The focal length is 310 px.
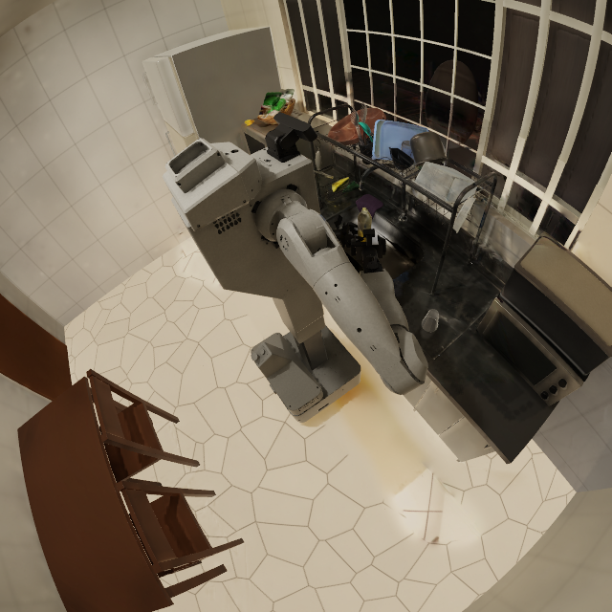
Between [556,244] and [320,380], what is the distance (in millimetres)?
1407

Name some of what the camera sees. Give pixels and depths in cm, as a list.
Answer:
- translucent plastic box [448, 186]: 91.7 cm
- toaster oven [544, 375]: 85.8 cm

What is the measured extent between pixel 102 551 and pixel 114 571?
113mm

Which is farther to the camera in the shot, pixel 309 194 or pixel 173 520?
pixel 173 520

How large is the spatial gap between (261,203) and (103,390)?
48.61 inches

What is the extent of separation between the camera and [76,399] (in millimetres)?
1393

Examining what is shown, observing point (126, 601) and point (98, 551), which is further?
point (98, 551)

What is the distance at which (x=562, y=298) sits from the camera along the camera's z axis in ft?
2.377

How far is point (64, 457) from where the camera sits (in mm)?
1204

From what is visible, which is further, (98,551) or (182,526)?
(182,526)

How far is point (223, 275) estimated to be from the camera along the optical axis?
90.8 centimetres

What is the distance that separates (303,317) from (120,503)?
1.233 m

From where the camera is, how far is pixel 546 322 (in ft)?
2.616

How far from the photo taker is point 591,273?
0.750 m

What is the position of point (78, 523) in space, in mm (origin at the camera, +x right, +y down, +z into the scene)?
(-1132, 1084, 1000)

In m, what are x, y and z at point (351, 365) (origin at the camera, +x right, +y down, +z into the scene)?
(0.270, 0.355, 1.826)

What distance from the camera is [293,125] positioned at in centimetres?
75.9

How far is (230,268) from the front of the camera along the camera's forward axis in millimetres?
905
